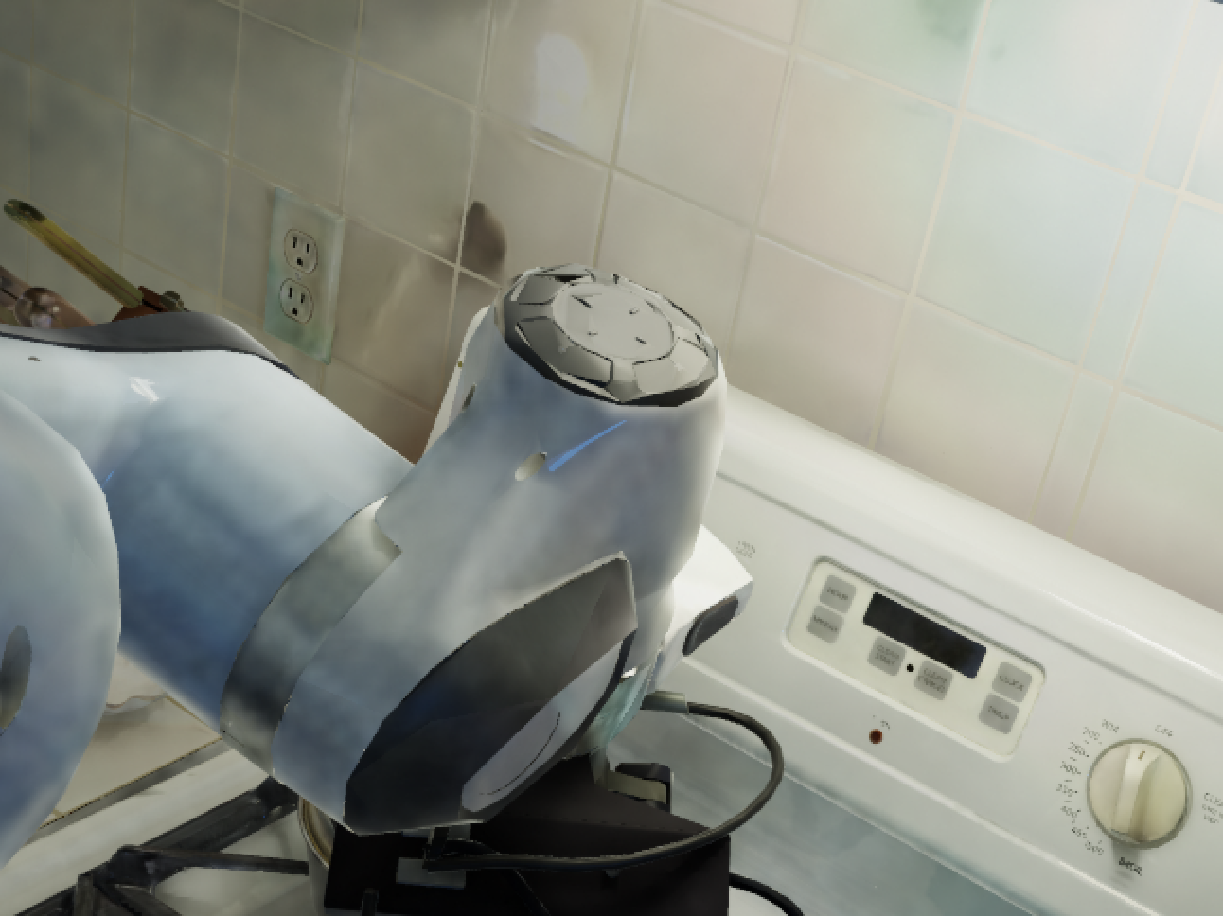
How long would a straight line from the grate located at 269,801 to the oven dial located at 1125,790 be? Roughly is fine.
49 cm

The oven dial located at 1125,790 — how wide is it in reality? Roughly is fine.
5 cm

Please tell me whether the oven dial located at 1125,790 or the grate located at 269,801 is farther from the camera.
The grate

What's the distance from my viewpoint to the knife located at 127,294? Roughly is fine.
100 cm

